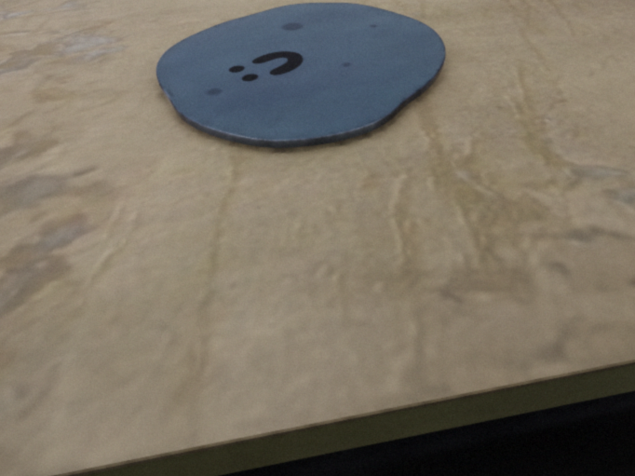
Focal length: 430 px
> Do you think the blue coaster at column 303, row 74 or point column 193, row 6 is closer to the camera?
The blue coaster at column 303, row 74
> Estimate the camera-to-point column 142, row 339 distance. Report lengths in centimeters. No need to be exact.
6 centimetres
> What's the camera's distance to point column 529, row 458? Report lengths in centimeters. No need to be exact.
6 centimetres
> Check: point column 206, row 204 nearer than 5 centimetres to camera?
No
